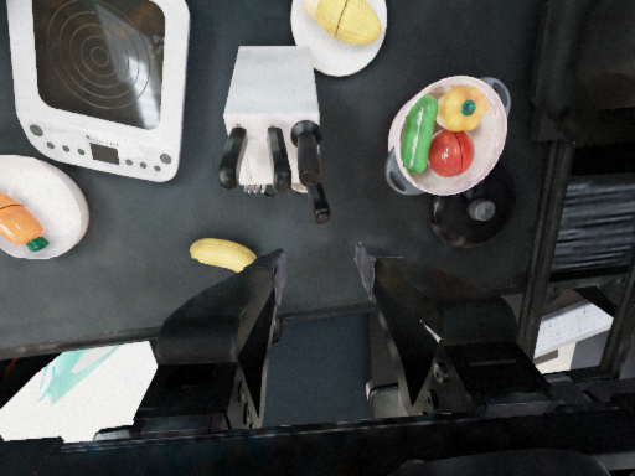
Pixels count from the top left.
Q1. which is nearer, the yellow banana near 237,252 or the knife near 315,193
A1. knife

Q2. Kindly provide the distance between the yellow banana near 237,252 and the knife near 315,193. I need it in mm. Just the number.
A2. 169

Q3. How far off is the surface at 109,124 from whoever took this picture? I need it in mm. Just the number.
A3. 282

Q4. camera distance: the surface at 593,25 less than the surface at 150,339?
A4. Yes

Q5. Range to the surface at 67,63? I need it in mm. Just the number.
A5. 263

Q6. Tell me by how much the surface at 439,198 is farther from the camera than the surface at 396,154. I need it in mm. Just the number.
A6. 60

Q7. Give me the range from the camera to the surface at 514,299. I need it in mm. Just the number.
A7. 740

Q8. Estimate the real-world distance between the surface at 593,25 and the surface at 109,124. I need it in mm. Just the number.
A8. 496

